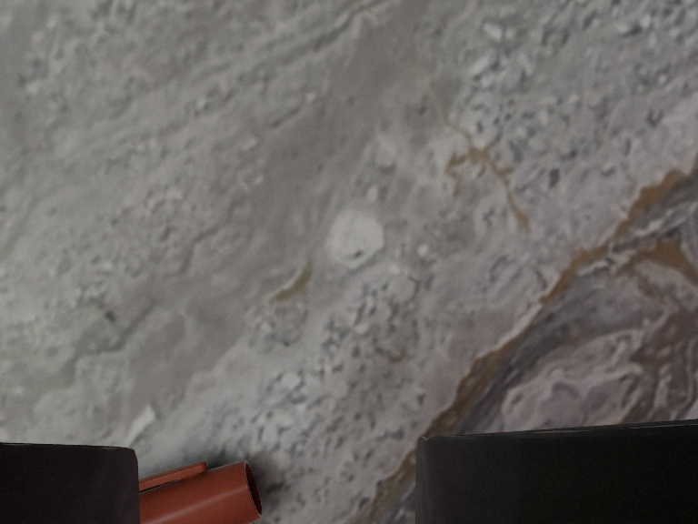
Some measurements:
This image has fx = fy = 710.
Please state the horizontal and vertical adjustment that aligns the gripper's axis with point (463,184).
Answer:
right 3.0 cm, up 3.7 cm
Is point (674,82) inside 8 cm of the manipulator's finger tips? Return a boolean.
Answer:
false
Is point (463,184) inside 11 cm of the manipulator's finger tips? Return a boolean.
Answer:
true
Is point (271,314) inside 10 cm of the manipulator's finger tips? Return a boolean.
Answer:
true
